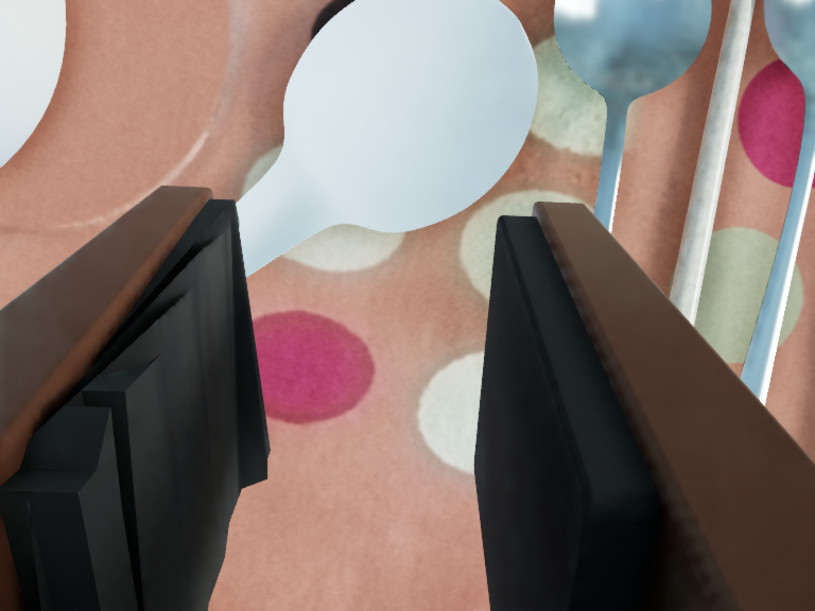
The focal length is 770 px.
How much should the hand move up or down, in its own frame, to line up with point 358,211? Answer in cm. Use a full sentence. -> The up/down move of the end effector in its own frame that lines it up with point 358,211 is 3.0 centimetres down.
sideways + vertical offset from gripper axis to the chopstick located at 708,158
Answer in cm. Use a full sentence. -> The sideways and vertical offset from the gripper's axis to the chopstick located at 708,158 is 7.9 centimetres right and 1.8 centimetres down.
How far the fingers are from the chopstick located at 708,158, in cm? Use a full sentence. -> The gap from the gripper tips to the chopstick located at 708,158 is around 15.6 centimetres.
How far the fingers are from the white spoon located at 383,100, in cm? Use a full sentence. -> The gap from the gripper tips to the white spoon located at 383,100 is around 14.0 centimetres.
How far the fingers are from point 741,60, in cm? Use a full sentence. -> The gap from the gripper tips to point 741,60 is around 16.7 centimetres.
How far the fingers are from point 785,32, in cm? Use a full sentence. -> The gap from the gripper tips to point 785,32 is around 17.7 centimetres.
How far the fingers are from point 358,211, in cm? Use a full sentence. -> The gap from the gripper tips to point 358,211 is around 12.9 centimetres.
